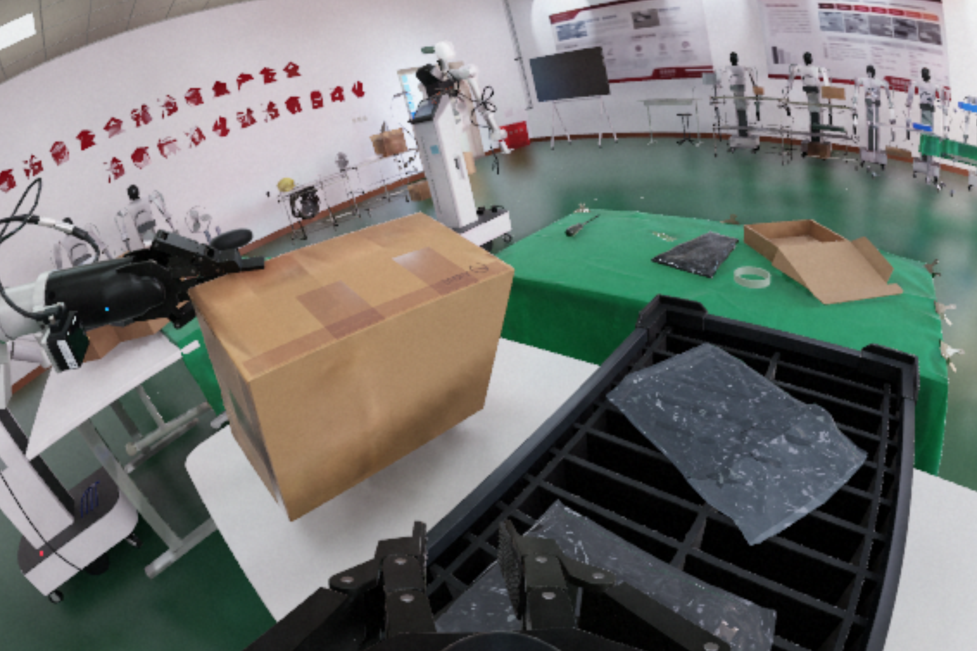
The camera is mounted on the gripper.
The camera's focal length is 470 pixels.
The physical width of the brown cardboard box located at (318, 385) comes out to 0.33m.
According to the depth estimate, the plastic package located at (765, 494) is 0.28m from the camera.
